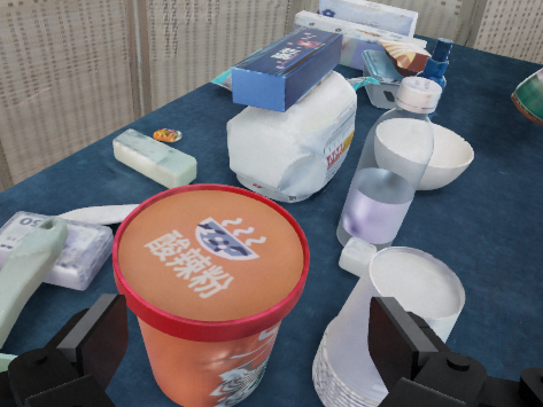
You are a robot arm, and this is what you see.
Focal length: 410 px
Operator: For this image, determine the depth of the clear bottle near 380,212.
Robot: 380 millimetres
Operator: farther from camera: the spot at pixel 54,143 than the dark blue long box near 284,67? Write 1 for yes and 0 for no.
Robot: 1
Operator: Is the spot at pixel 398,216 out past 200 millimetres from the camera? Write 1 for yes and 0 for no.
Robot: 1
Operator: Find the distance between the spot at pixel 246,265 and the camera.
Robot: 234 millimetres
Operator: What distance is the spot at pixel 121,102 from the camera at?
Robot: 1296 millimetres
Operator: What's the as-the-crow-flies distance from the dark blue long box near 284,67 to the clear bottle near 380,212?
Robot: 159 millimetres
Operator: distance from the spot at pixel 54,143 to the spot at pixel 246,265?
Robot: 1145 millimetres
